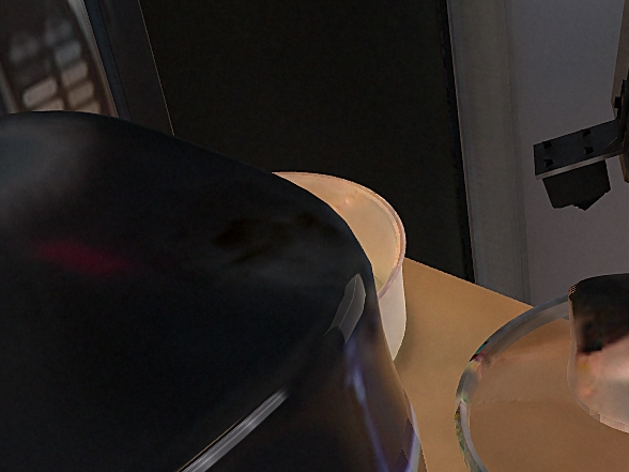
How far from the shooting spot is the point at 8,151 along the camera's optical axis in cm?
40.3

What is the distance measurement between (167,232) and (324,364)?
8.0cm

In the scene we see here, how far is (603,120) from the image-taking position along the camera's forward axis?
2.859 feet

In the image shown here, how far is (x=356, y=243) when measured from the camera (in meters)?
0.320

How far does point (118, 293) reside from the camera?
0.311 m

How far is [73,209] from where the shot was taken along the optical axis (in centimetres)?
35.7

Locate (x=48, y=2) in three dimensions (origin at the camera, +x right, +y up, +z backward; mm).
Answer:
(-161, 142, -652)

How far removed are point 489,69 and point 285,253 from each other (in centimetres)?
48.0

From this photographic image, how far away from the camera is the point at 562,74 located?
802 mm

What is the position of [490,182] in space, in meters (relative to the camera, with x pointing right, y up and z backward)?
(0.136, 0.041, -0.819)

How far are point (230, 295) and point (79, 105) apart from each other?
41.9cm

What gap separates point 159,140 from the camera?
390 millimetres

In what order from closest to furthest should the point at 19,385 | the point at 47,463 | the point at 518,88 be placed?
the point at 47,463, the point at 19,385, the point at 518,88

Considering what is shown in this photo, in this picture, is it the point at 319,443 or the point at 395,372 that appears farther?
the point at 395,372

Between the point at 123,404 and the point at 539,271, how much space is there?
2.087ft

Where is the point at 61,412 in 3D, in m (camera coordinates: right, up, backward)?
(-0.064, -0.045, -0.273)

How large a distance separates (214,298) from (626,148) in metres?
0.181

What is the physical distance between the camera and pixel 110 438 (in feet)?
0.865

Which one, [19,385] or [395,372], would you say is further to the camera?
[395,372]

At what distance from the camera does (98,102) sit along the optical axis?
2.298ft

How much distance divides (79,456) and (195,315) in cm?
5.5

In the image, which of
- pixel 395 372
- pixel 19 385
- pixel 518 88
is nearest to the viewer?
pixel 19 385
